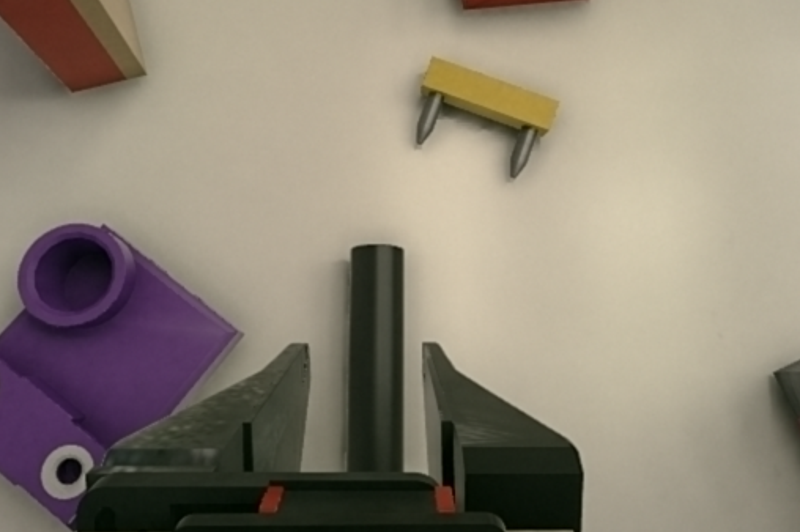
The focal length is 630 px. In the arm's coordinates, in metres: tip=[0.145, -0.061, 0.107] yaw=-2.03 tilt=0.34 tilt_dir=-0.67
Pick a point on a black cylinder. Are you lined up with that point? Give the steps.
Black cylinder: pixel (370, 340)
Where the gripper would land: (364, 390)
Gap right in the picture ≈ 0.002 m
Gap up in the picture ≈ 0.017 m
Picture right, in the arm's axes = (cos(yaw), sin(yaw)) = (cos(-2.03), sin(-2.03)) = (-0.443, -0.896)
Picture up, in the arm's axes = (-sin(yaw), cos(yaw)) = (0.896, -0.443)
Move = gap right * picture right + gap up * picture up = 0.002 * (-0.443, -0.896) + 0.017 * (0.896, -0.443) = (0.014, -0.009) m
New position = tip + move = (0.145, -0.061) + (0.014, -0.009) = (0.159, -0.070) m
Distance to move = sqrt(0.014^2 + (-0.009)^2) = 0.017 m
Lined up (within 0.02 m)? 0.017 < 0.02, so yes
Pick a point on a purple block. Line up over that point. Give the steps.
Purple block: pixel (96, 348)
Where the gripper would land: (364, 390)
Gap right in the picture ≈ -0.088 m
Gap up in the picture ≈ 0.014 m
Picture right, in the arm's axes = (cos(yaw), sin(yaw)) = (cos(-2.03), sin(-2.03)) = (-0.443, -0.896)
Picture up, in the arm's axes = (-sin(yaw), cos(yaw)) = (0.896, -0.443)
Move = gap right * picture right + gap up * picture up = -0.088 * (-0.443, -0.896) + 0.014 * (0.896, -0.443) = (0.052, 0.073) m
New position = tip + move = (0.145, -0.061) + (0.052, 0.073) = (0.197, 0.012) m
Distance to move = sqrt(0.052^2 + 0.073^2) = 0.090 m
Lined up to begin with (within 0.02 m)? 0.090 >= 0.02, so no
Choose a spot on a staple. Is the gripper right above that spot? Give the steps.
Staple: pixel (452, 77)
Where the gripper would land: (364, 390)
Gap right in the picture ≈ 0.035 m
Gap up in the picture ≈ 0.120 m
Picture right, in the arm's axes = (cos(yaw), sin(yaw)) = (cos(-2.03), sin(-2.03)) = (-0.443, -0.896)
Picture up, in the arm's axes = (-sin(yaw), cos(yaw)) = (0.896, -0.443)
Move = gap right * picture right + gap up * picture up = 0.035 * (-0.443, -0.896) + 0.120 * (0.896, -0.443) = (0.092, -0.085) m
New position = tip + move = (0.145, -0.061) + (0.092, -0.085) = (0.237, -0.146) m
Distance to move = sqrt(0.092^2 + (-0.085)^2) = 0.125 m
Lined up (within 0.02 m)? 0.125 >= 0.02, so no
